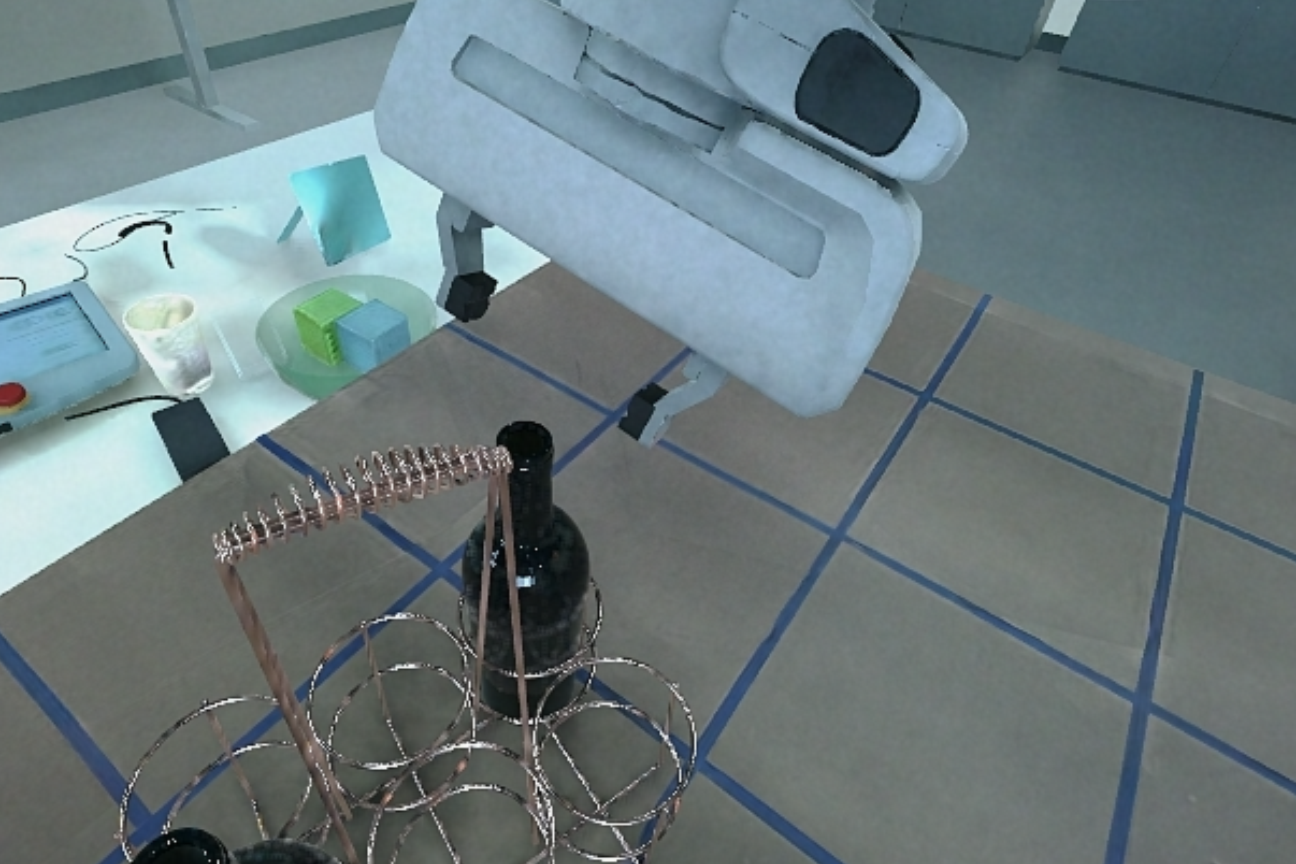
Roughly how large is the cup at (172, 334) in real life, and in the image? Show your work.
Real size ≈ 11.5 cm
Opposite edges: (148, 296), (206, 386)
Size in the image = √((206 − 148)² + (386 − 296)²) = 107 px
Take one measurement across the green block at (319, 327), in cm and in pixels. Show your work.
Real size ≈ 8.6 cm
Opposite edges: (311, 354), (333, 288)
Size in the image = √((333 − 311)² + (354 − 288)²) = 70 px
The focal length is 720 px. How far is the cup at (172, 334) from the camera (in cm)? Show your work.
Distance from the camera = focal length × real size / size in the image = 720 × 11.5 / 107 = 77.4 cm
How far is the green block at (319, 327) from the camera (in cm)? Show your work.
Distance from the camera = focal length × real size / size in the image = 720 × 8.6 / 70 = 88.5 cm
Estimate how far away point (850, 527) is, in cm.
63.8
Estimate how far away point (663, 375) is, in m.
0.78
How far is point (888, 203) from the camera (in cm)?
19.7
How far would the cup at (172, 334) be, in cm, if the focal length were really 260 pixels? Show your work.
Distance from the camera = focal length × real size / size in the image = 260 × 11.5 / 107 = 27.9 cm
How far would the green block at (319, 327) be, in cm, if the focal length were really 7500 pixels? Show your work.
Distance from the camera = focal length × real size / size in the image = 7500 × 8.6 / 70 = 921.4 cm
